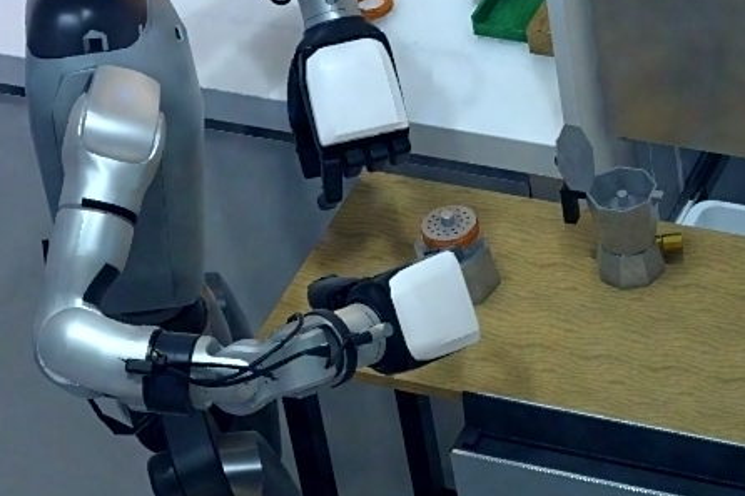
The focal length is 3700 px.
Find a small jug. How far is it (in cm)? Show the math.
Pixel: (610, 204)
Edge pixels: (554, 163), (656, 230)
Apparent span = √((656 − 554)² + (230 − 163)²) = 122 px
Physical span ≈ 11.1 cm
Depth = focal length × physical span ÷ apparent span = 3700 × 11.1 ÷ 122 = 336.6 cm
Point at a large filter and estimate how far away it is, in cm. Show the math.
Pixel: (440, 222)
Edge pixels: (420, 223), (476, 223)
Apparent span = 476 − 420 = 56 px
Physical span ≈ 5.1 cm
Depth = focal length × physical span ÷ apparent span = 3700 × 5.1 ÷ 56 = 337.0 cm
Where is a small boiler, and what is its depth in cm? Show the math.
Pixel: (627, 269)
Edge pixels: (598, 268), (663, 260)
Apparent span = √((663 − 598)² + (268 − 260)²) = 65 px
Physical span ≈ 5.8 cm
Depth = focal length × physical span ÷ apparent span = 3700 × 5.8 ÷ 65 = 330.2 cm
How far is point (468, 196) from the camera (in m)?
3.452
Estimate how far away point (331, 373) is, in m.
2.983
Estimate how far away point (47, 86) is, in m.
3.130
